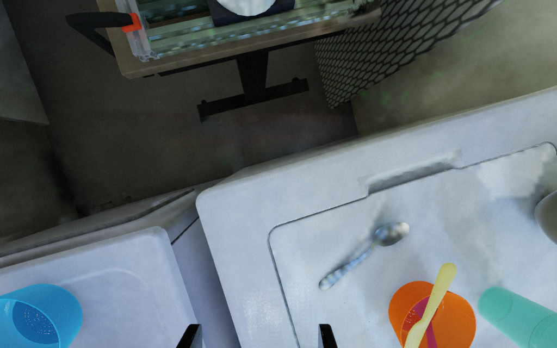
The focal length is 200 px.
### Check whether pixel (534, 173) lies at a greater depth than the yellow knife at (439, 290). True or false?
True.

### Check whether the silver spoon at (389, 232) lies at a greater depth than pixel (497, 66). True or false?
False.

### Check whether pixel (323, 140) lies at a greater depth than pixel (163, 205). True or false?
True.

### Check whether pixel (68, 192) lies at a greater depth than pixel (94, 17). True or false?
True.

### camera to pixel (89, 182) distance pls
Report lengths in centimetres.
Roughly 112cm.

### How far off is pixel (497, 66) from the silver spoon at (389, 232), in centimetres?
Roughly 55cm.

